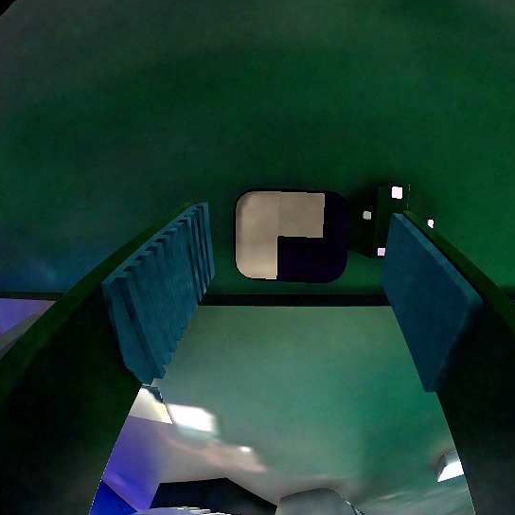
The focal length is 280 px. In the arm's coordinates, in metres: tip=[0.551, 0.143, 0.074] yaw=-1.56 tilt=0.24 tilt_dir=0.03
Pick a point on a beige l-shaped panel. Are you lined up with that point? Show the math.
Beige l-shaped panel: at (299, 218)
Going straight down, the gripper lands at: (297, 233)
Offset right in the image ≈ 0.000 m
Offset up in the image ≈ 0.006 m
Image right, in the arm's axes = (cos(yaw), sin(yaw)) = (cos(-1.56), sin(-1.56)) = (0.011, -1.000)
Image up, in the arm's axes = (-sin(yaw), cos(yaw)) = (1.000, 0.011)
Move = offset right · image right + offset up · image up = 0.000 · (0.011, -1.000) + 0.006 · (1.000, 0.011) = (0.006, 0.000) m
Goal = tip + move = (0.551, 0.143) + (0.006, 0.000) = (0.557, 0.143) m
Distance to move = √(0.006² + 0.000²) = 0.006 m
Lined up (within 0.02 m)? 0.006 < 0.02, so yes
